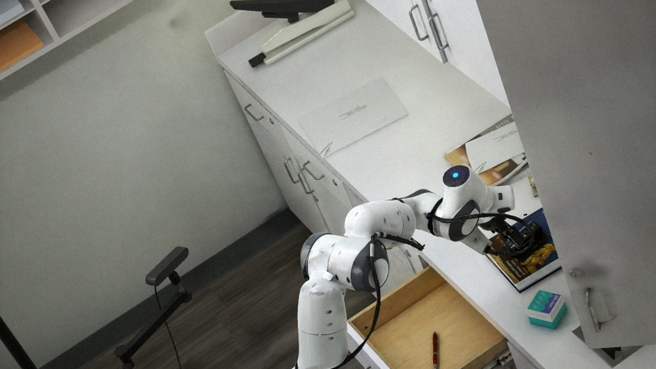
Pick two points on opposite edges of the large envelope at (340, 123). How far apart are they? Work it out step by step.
Real size ≈ 30.0 cm
Edges: (310, 139), (394, 96)
Apparent size = √((394 - 310)² + (139 - 96)²) = 94 px
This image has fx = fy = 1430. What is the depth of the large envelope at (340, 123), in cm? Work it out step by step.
Depth = focal length · real size / apparent size = 1430 · 30.0 / 94 = 456.4 cm
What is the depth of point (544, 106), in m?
2.474
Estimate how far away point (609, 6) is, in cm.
230.2
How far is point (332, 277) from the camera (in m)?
3.175
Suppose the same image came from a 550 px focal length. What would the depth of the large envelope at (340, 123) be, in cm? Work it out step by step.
Depth = focal length · real size / apparent size = 550 · 30.0 / 94 = 175.5 cm
